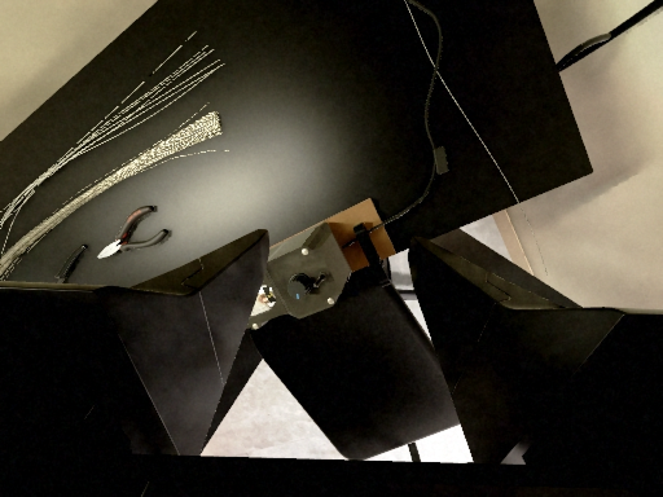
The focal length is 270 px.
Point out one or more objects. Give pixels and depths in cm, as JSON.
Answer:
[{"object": "wire cutters", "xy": [77, 254], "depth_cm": 41.7}, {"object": "control knob", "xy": [301, 287], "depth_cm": 23.7}, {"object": "pliers", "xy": [131, 219], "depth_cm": 38.0}]

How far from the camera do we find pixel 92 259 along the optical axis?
16.72 inches

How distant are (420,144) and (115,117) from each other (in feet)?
1.297

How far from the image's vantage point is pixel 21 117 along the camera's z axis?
0.428 metres

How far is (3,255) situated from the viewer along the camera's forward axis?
456mm

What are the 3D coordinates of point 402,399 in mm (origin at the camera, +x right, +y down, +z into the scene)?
(207, 442, 785)

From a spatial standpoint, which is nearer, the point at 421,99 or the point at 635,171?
the point at 421,99

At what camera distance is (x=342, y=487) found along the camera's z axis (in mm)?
29

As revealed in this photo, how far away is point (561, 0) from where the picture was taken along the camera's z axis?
36.6 cm

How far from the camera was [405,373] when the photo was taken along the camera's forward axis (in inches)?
29.98

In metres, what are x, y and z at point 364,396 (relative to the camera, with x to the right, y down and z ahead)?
(0.099, 0.446, 0.806)

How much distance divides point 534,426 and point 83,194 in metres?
0.534

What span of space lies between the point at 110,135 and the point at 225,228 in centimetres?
20.0

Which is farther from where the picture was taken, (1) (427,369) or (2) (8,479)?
(1) (427,369)

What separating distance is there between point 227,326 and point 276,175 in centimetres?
28.9

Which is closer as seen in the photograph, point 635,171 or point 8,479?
point 8,479

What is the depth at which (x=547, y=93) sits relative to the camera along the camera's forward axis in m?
0.270

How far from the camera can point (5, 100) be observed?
15.31 inches
